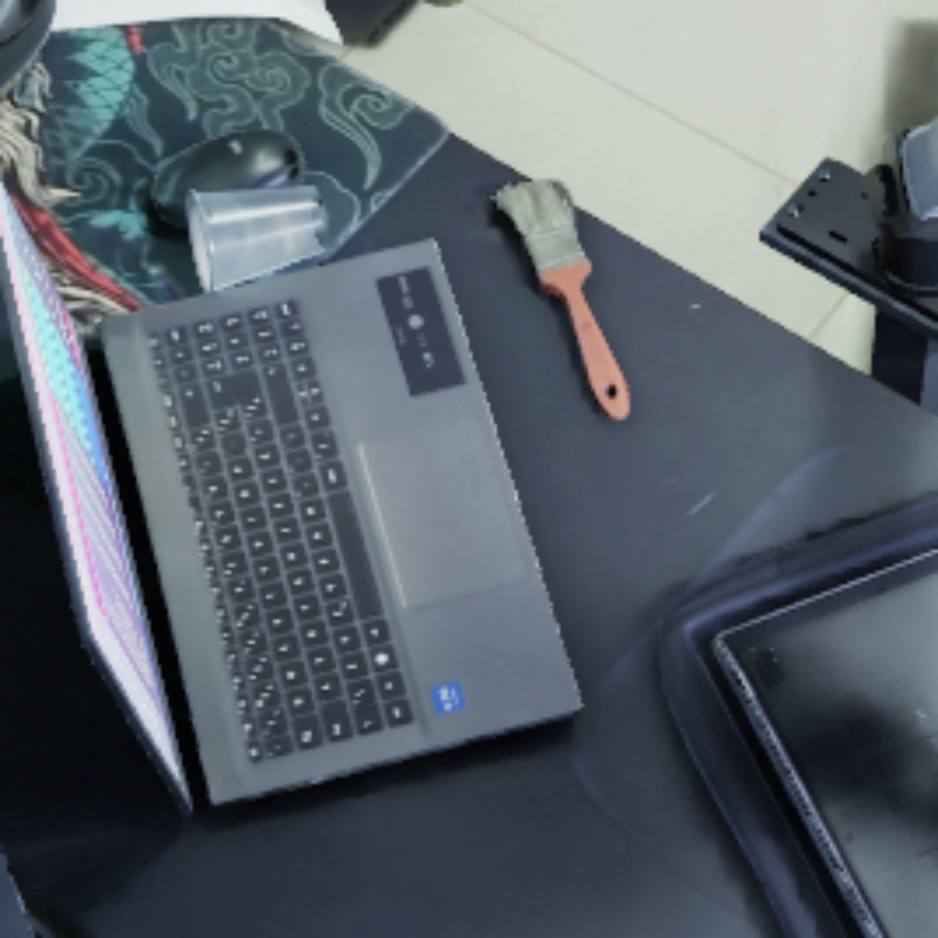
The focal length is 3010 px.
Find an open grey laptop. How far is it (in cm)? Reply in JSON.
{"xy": [337, 439], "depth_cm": 191.8}
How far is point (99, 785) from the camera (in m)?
1.81
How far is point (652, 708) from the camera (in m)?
1.82
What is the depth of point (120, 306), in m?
2.02
